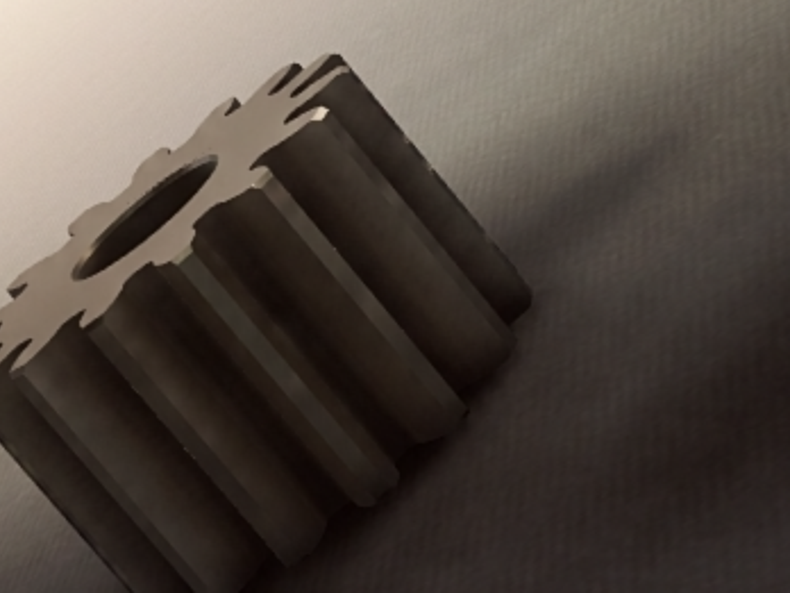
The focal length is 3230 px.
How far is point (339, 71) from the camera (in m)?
0.262
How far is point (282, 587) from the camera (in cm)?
25.1
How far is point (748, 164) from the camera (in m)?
0.258
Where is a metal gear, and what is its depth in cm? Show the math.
Position in the image: (244, 382)
Opposite edges: (54, 506), (441, 179)
Apparent span = √((441 − 54)² + (506 − 179)²) = 507 px
Physical span ≈ 4.1 cm
Depth = focal length × physical span ÷ apparent span = 3230 × 4.1 ÷ 507 = 26.1 cm
